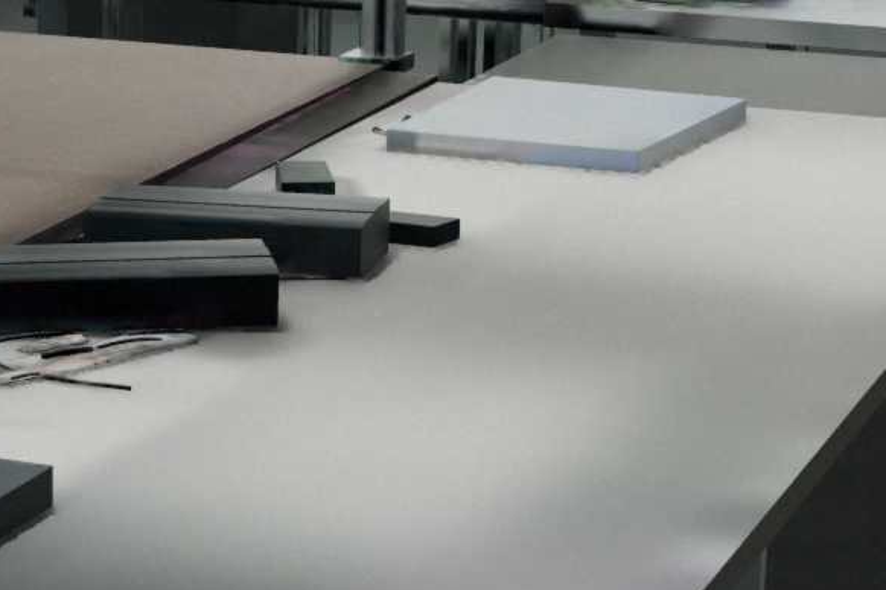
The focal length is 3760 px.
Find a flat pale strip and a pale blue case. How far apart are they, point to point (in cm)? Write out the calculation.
Flat pale strip: pixel (29, 364), depth ≈ 280.0 cm
Pale blue case: pixel (501, 116), depth ≈ 380.3 cm
Difference across the image ≈ 48.7 cm
Depth difference = 380.3 − 280.0 = 100.3 cm
Total distance = √(difference across the image² + depth difference²) = √(48.7² + 100.3²) = 111.5 cm
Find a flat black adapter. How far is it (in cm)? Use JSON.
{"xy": [401, 231], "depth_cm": 327.8}
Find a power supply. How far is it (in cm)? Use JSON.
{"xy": [239, 280], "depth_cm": 293.2}
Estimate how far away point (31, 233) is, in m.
3.222
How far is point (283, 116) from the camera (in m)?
3.857
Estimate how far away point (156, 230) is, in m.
3.145
